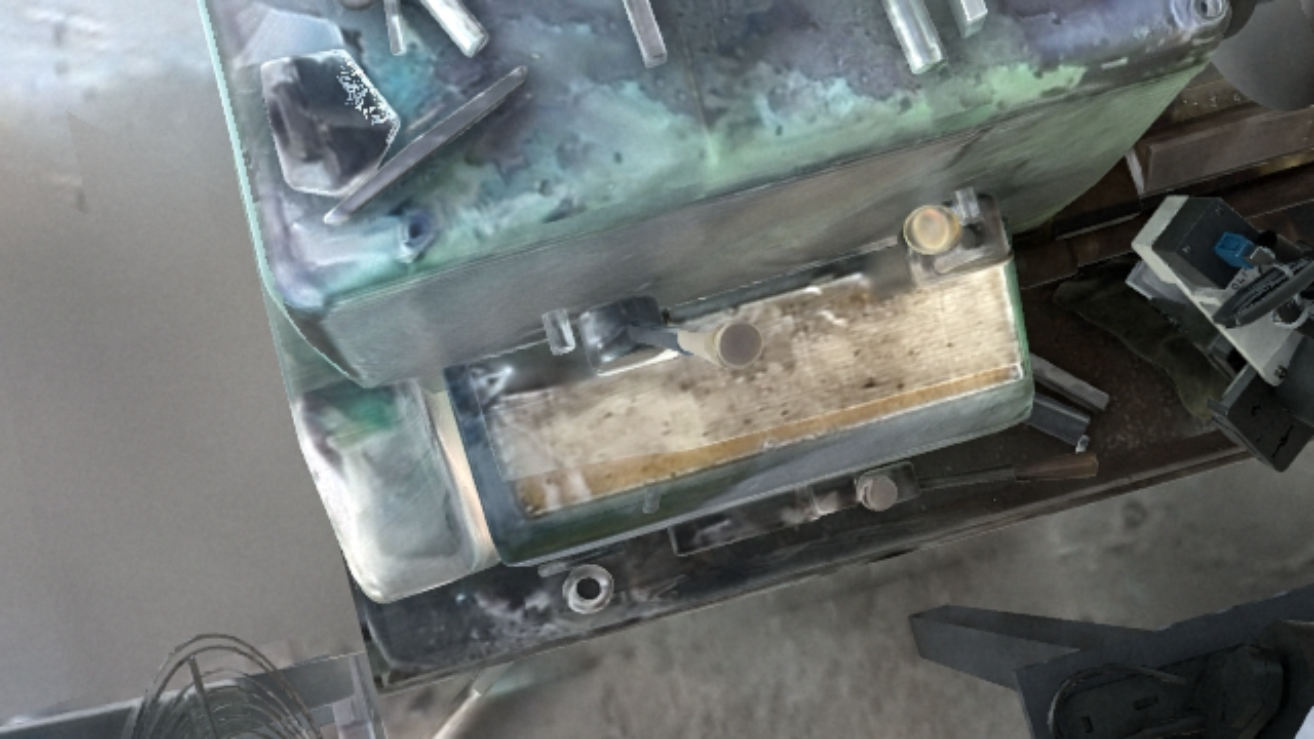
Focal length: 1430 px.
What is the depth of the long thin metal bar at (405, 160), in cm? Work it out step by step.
Physical span ≈ 9.4 cm
Opposite edges: (324, 222), (527, 68)
Apparent span = sqrt((527 - 324)^2 + (222 - 68)^2) = 255 px
Distance = focal length * physical span / apparent span = 1430 * 9.4 / 255 = 52.7 cm
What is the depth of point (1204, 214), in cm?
60.8
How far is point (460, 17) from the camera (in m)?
0.530
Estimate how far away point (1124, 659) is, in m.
0.816
